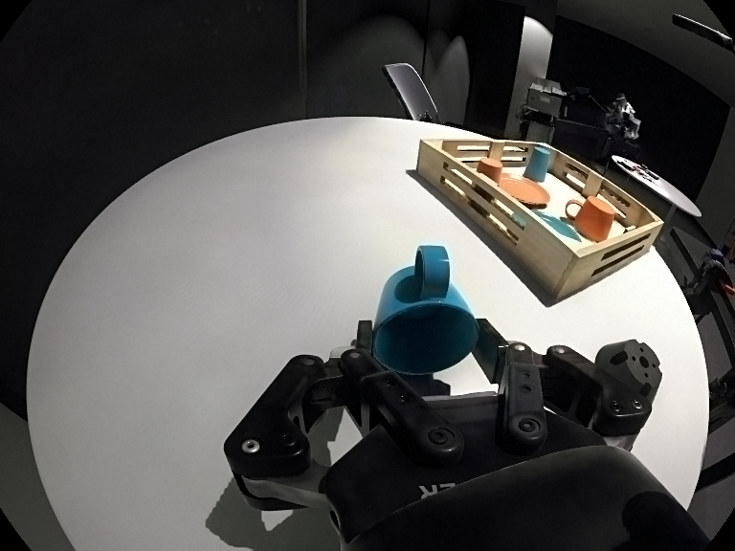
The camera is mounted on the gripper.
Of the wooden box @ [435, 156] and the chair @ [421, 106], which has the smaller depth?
the wooden box
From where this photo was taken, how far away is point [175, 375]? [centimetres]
17 cm
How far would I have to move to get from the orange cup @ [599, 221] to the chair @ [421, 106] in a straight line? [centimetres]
84 cm
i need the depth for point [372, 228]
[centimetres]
31 cm
